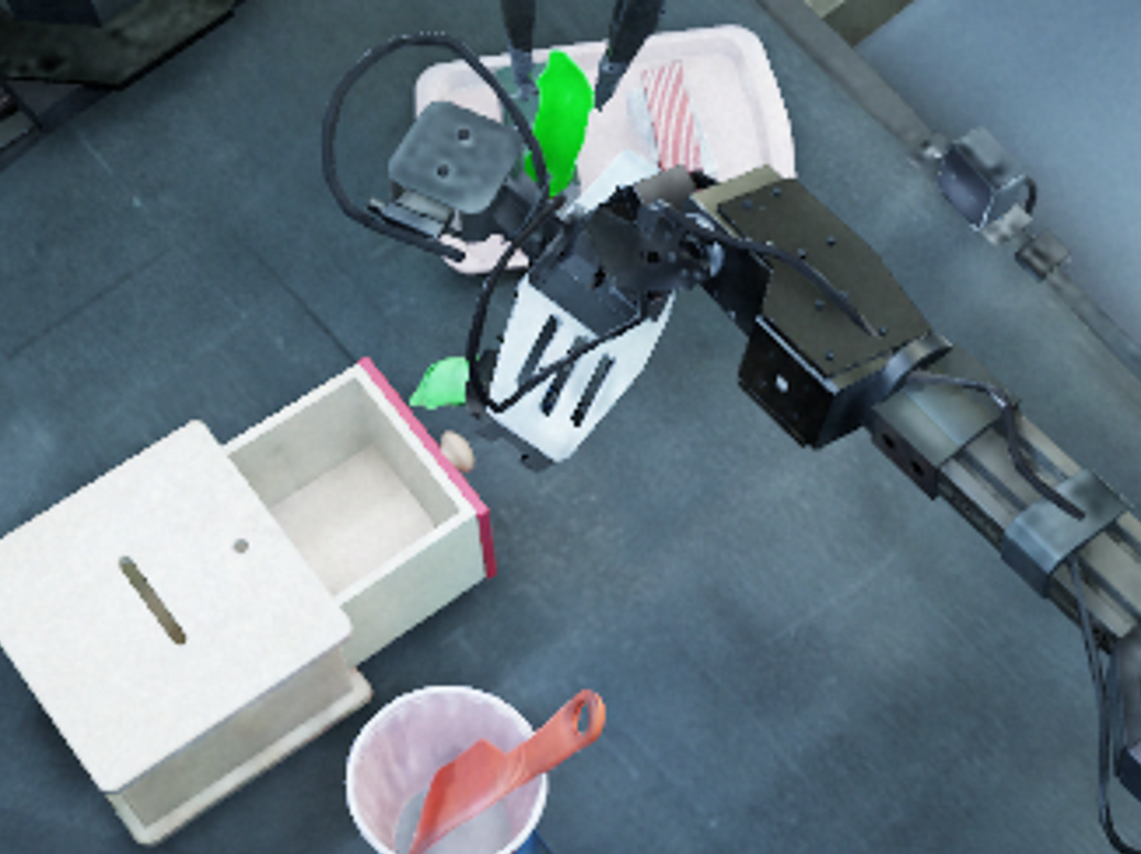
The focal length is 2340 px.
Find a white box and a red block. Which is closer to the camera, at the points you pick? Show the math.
White box: at (232, 638), depth: about 119.8 cm
Red block: at (670, 96), depth: about 142.2 cm
Comparison: 119.8 < 142.2
Closer: white box
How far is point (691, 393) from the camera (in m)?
1.387
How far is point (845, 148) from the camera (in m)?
1.458
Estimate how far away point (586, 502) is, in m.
1.357
